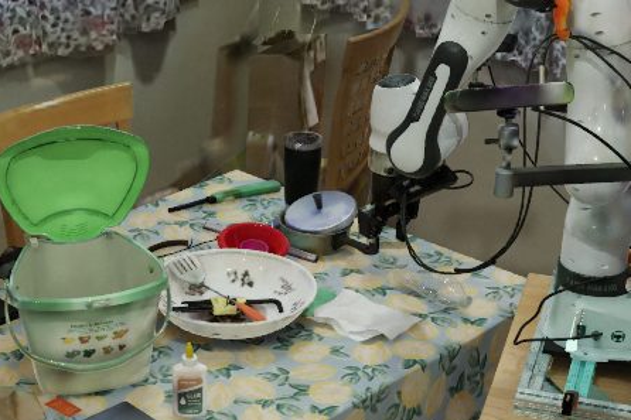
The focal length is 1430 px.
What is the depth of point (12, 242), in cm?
332.9
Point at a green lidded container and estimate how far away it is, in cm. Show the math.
Location: (92, 323)
Opposite edges: (61, 127), (101, 390)
Apparent span = sqrt((101 - 61)^2 + (390 - 127)^2) = 266 px
Physical span ≈ 46.9 cm
Distance from the camera = focal length * physical span / apparent span = 1430 * 46.9 / 266 = 252.1 cm
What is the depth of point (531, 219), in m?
4.137
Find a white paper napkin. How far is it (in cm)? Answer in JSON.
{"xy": [355, 307], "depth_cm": 282.5}
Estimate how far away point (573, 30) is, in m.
2.248
